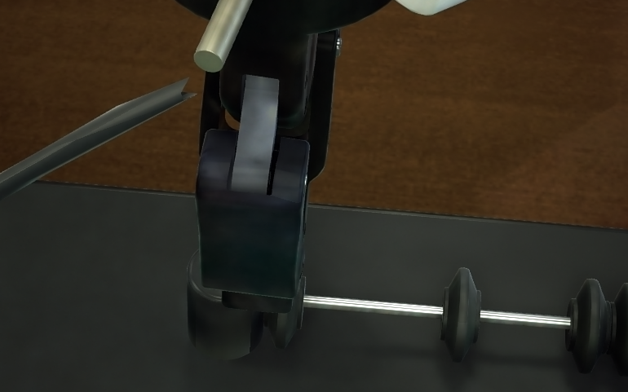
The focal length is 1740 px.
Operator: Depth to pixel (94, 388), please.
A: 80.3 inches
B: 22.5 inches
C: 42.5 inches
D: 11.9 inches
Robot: B
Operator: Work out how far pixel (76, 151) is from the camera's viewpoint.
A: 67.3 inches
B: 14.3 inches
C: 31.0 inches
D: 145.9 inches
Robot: B
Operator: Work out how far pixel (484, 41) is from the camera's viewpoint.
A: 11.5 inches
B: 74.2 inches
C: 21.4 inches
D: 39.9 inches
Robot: B
